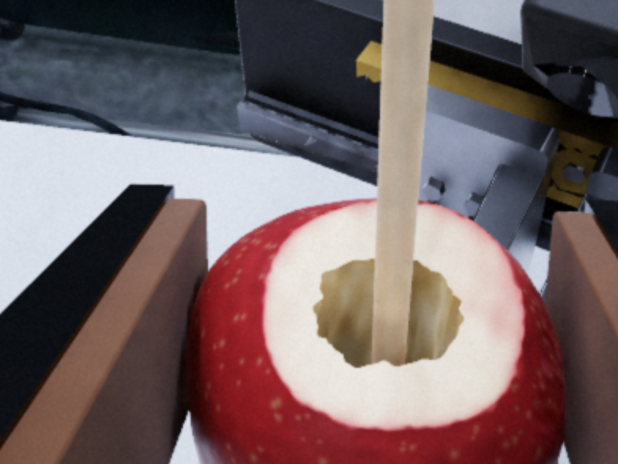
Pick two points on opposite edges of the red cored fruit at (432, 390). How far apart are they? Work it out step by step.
Actual span ≈ 2.8 cm
Edges: (187, 390), (565, 390)
Span in pixels = 565 - 187 = 378 px
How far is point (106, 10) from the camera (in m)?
1.311
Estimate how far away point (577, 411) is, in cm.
6.9
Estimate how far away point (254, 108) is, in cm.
19.2
